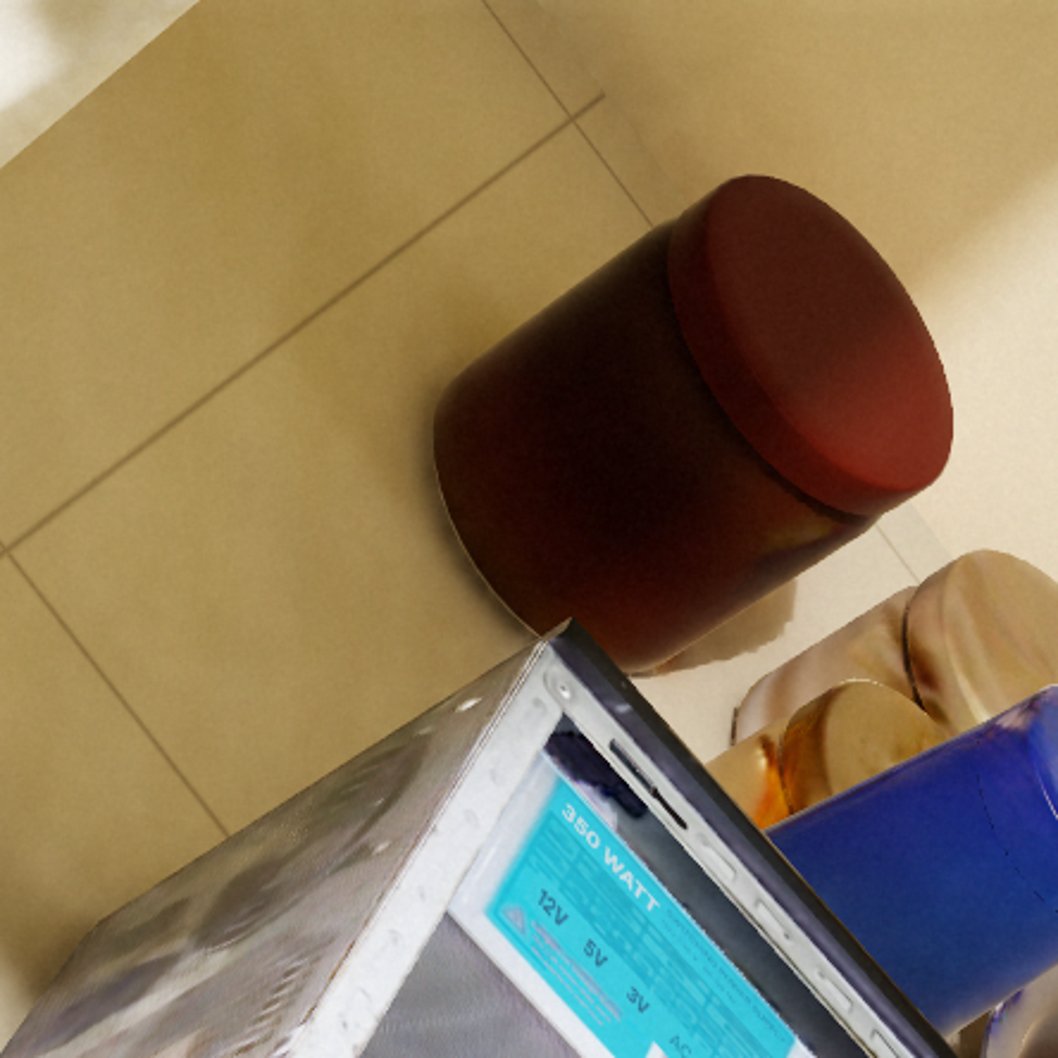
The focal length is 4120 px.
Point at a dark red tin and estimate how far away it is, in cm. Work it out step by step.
Location: (646, 489)
Edge pixels: (526, 319), (730, 619)
Size in the image = √((730 - 526)² + (619 - 319)²) = 363 px
Real size ≈ 11.8 cm
Distance from the camera = focal length × real size / size in the image = 4120 × 11.8 / 363 = 133.9 cm
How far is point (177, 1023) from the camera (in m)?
0.976
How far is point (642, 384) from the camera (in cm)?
128.8
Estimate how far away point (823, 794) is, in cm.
125.8
